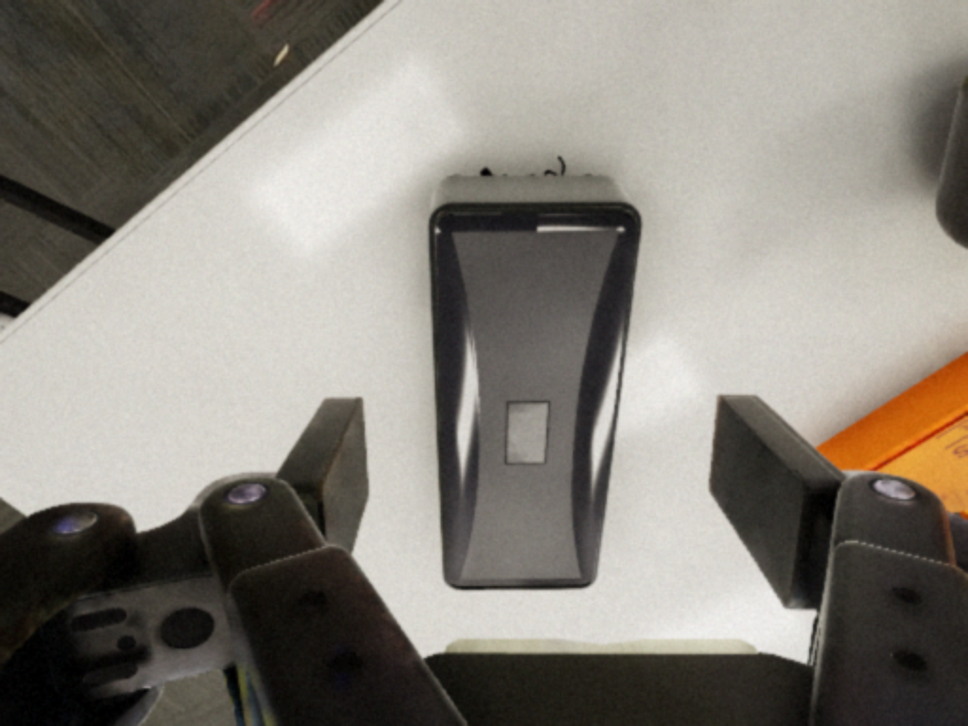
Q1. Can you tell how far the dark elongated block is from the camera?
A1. 18.6 cm.

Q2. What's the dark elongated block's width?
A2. 4.7 cm.

